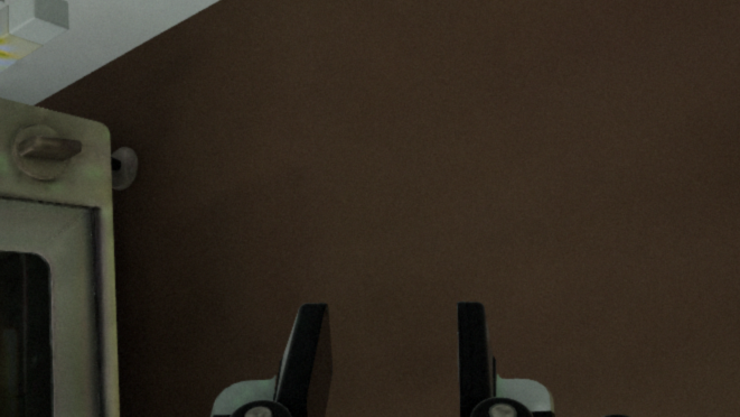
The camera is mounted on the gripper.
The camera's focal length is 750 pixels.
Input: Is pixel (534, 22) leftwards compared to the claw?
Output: no
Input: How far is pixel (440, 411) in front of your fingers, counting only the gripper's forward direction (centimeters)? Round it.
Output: 16 cm
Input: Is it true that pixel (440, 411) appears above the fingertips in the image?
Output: no
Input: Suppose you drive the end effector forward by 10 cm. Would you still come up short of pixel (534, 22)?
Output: yes
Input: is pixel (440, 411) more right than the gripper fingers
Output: yes
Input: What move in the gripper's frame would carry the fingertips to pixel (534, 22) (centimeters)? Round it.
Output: right 7 cm, up 3 cm, forward 25 cm
